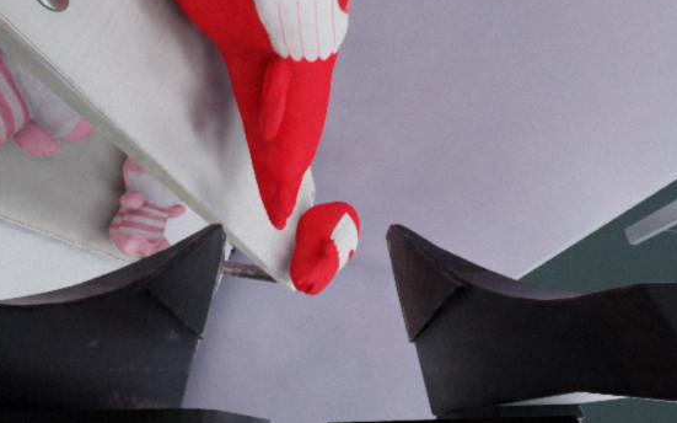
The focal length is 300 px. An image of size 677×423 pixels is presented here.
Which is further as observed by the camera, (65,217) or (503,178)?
(503,178)

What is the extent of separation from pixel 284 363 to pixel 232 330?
0.201 meters

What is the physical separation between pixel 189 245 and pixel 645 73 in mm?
523

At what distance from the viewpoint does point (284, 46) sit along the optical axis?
0.473 feet

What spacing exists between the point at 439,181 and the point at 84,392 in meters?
0.602

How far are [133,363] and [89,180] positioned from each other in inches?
17.90

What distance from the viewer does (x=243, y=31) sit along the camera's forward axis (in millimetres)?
141

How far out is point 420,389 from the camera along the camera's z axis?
88.6 cm

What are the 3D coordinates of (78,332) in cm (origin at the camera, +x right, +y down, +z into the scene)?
(-5.4, 2.5, 6.1)

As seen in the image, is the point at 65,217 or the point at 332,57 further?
the point at 65,217

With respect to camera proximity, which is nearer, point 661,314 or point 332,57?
point 661,314

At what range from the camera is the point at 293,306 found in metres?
1.008

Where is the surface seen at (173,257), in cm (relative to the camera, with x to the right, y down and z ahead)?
(-5.6, 1.6, 10.0)

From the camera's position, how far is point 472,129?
18.94 inches

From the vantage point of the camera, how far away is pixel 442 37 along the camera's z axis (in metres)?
0.367

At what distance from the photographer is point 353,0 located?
344 mm

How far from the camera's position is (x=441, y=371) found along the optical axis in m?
0.103
